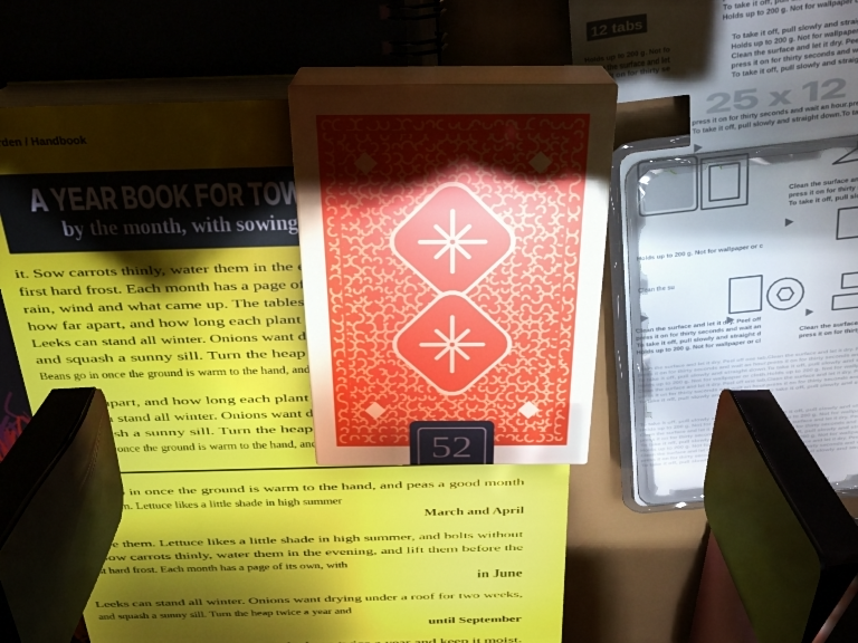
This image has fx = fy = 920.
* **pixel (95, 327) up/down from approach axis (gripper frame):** down 2.8 cm
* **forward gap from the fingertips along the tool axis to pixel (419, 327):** 5.9 cm
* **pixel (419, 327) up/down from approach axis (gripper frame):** down 1.8 cm
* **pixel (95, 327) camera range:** 22.9 cm
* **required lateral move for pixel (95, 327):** left
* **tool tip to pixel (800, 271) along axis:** 10.2 cm
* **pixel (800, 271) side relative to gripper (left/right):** right
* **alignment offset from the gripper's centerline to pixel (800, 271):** right 10.2 cm; down 2.3 cm
